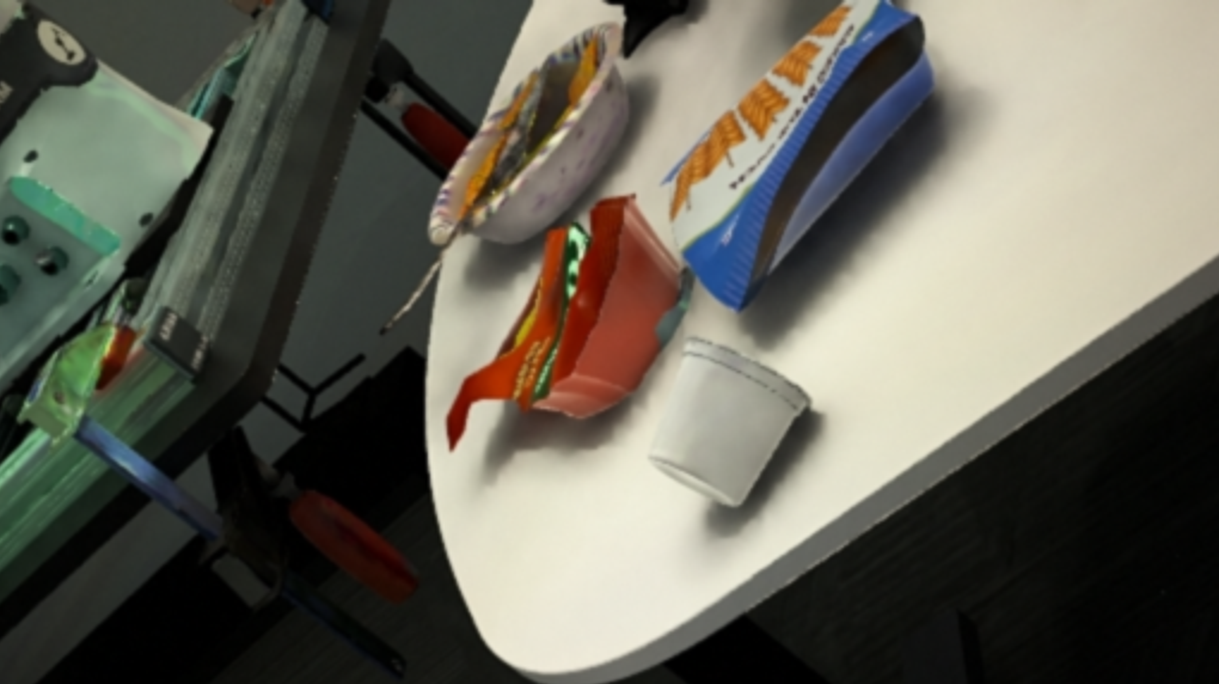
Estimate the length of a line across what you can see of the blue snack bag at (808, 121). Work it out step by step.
Physical size: about 12.9 cm
Endpoints: (688, 262), (903, 12)
Size in the image = sqrt((903 - 688)^2 + (262 - 12)^2) = 330 px
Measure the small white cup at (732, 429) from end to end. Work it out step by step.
Physical size: about 4.1 cm
Endpoints: (669, 397), (774, 450)
Size in the image = sqrt((774 - 669)^2 + (450 - 397)^2) = 118 px
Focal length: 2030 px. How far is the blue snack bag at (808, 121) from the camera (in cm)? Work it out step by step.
Distance = focal length * physical size / size in the image = 2030 * 12.9 / 330 = 79.4 cm
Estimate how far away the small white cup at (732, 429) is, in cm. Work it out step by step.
Distance = focal length * physical size / size in the image = 2030 * 4.1 / 118 = 70.5 cm
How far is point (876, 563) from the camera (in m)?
2.088
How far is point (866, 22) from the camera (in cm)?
80.2
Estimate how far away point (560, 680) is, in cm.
76.1
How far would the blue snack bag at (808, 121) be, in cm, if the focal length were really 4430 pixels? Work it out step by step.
Distance = focal length * physical size / size in the image = 4430 * 12.9 / 330 = 173.2 cm
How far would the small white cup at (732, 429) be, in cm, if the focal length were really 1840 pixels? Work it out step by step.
Distance = focal length * physical size / size in the image = 1840 * 4.1 / 118 = 63.9 cm
